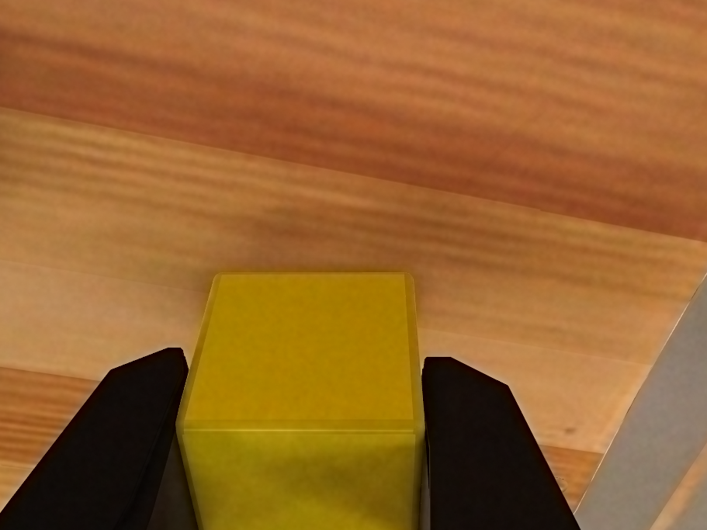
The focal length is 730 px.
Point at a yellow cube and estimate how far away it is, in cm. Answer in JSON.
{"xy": [279, 412], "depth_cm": 8.6}
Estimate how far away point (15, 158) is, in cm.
11.9
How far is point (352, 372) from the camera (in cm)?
9.1
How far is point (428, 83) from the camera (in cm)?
11.3
